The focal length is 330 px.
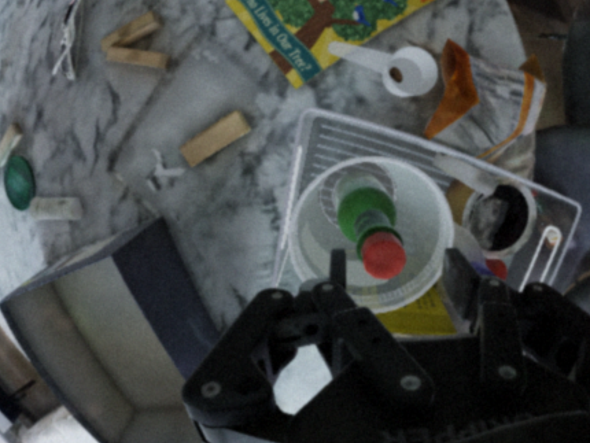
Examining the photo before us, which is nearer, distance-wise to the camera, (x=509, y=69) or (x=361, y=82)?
(x=509, y=69)

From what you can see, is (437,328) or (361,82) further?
(361,82)

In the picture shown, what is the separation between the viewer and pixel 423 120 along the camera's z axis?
1.032ft

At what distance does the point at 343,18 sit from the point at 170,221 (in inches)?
11.65

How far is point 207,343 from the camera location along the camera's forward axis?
0.38 meters

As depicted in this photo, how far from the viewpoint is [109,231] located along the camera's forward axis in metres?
0.39

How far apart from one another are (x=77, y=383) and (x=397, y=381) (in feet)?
1.83

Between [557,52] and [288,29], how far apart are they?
1197mm

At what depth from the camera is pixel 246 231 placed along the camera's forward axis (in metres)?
0.37

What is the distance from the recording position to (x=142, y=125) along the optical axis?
0.35 meters

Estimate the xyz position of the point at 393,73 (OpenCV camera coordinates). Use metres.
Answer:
(0.093, -0.150, 0.295)

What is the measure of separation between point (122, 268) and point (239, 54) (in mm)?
241

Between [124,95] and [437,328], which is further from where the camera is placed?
[124,95]

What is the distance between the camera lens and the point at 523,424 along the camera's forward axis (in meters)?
0.03

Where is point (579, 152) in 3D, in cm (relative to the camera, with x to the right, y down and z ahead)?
(55.6, -15.1, 46.6)

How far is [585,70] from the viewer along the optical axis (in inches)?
18.65

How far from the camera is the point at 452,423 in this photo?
58 millimetres
